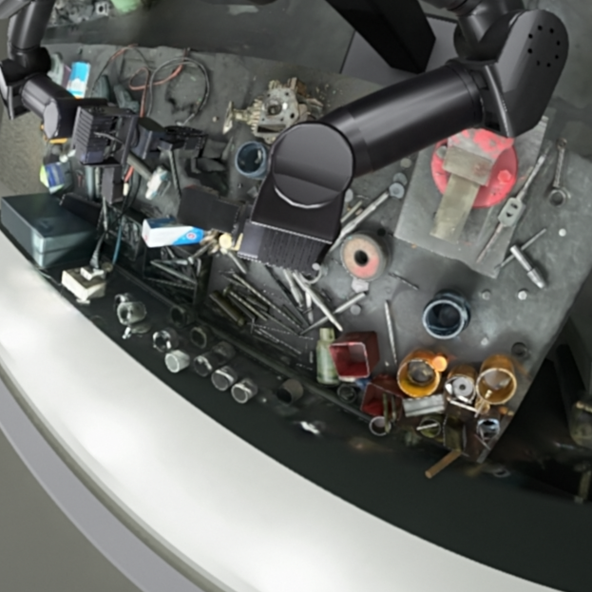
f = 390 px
Operator: which one is more distant point <339, 263> or the dark blue tool case located at <69, 239>
Robot: the dark blue tool case located at <69, 239>
Operator: Depth-wise, point <475, 38> or point <164, 178>: which comes first?
Robot: point <475, 38>
Operator: I need to know which is nearer the camera, the dark blue container located at <453, 319> or the red square container located at <352, 353>.
Robot: the dark blue container
Operator: depth of the metal engine casing located at <276, 112>
Robot: 28.6 inches
